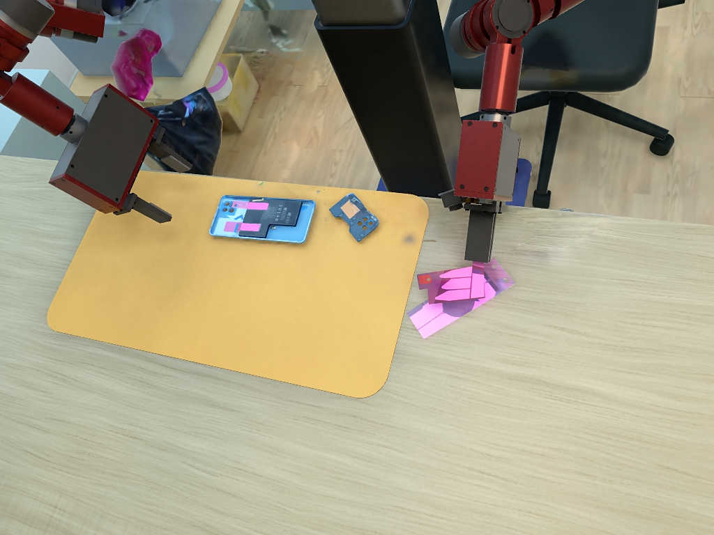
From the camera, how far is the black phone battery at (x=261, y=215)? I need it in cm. 90.2cm
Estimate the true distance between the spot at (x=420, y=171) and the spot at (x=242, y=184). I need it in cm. 47.5cm
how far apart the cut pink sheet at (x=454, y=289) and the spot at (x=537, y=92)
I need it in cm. 107.7cm
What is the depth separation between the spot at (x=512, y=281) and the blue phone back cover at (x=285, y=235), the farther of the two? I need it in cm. 12.4cm
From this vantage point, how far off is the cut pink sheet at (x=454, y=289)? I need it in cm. 74.5cm
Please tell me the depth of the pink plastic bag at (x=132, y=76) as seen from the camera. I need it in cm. 144.8cm
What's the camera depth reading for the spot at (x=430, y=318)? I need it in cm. 76.5cm
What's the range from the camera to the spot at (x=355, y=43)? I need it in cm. 98.8cm
